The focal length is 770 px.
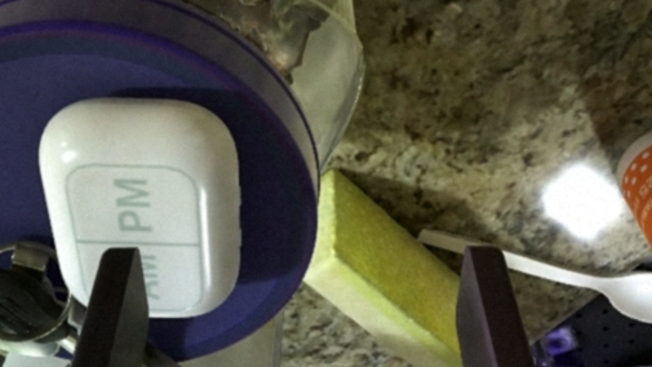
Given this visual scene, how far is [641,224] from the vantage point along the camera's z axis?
376 millimetres

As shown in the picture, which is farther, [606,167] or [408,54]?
[606,167]

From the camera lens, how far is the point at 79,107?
166 mm

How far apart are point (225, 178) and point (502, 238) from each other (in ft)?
0.95

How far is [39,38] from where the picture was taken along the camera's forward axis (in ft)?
0.55

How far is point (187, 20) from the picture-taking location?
0.18m

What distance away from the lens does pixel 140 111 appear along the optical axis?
165 millimetres

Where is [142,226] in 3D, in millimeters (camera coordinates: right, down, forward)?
(-41, 10, 172)

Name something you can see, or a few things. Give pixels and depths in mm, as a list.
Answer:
- small white case (169,151): 162 mm
- keys (17,295): 196 mm

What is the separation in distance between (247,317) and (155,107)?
79 millimetres

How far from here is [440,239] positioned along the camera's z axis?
0.43m

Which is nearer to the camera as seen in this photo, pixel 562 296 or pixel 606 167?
pixel 606 167

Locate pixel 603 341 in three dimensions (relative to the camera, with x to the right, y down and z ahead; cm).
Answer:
(28.3, 16.2, 79.8)

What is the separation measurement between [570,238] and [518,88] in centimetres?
10.4

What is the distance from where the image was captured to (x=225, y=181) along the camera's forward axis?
0.560 feet

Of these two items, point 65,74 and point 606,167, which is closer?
point 65,74

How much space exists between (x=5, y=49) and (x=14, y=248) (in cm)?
5.4

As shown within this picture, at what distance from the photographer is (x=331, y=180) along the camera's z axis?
39.2 cm
